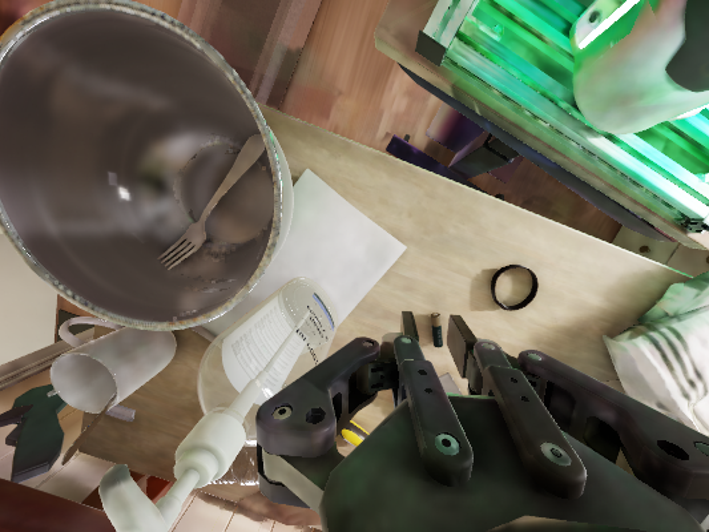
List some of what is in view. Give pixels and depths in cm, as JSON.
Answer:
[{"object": "black ring", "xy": [534, 278], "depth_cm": 31.5}, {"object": "dark green clamp", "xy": [31, 412], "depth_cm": 40.4}, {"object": "metal fork", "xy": [198, 230], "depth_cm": 33.0}, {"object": "white mug", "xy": [124, 373], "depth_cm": 31.9}]

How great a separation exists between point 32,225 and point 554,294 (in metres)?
0.586

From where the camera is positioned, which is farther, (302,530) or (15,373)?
(15,373)

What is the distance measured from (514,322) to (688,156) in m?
0.355

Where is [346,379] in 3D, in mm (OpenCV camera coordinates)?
(-1, 44, 95)

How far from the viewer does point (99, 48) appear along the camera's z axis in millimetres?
227

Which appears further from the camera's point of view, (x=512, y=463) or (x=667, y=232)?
(x=667, y=232)

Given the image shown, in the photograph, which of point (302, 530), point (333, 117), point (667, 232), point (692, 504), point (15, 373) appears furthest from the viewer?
point (333, 117)

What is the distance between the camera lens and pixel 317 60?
43.83 inches

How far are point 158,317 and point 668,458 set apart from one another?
33.3 centimetres

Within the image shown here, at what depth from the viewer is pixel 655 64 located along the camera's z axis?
0.209 metres

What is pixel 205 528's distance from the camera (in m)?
0.474

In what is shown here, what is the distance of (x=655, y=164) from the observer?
299mm

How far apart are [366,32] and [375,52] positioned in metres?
0.085

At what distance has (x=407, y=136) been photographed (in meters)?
1.063

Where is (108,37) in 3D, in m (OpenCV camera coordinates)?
(-0.195, -0.185, 0.219)

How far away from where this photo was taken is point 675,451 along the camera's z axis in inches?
2.34

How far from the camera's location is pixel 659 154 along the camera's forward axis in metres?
0.294
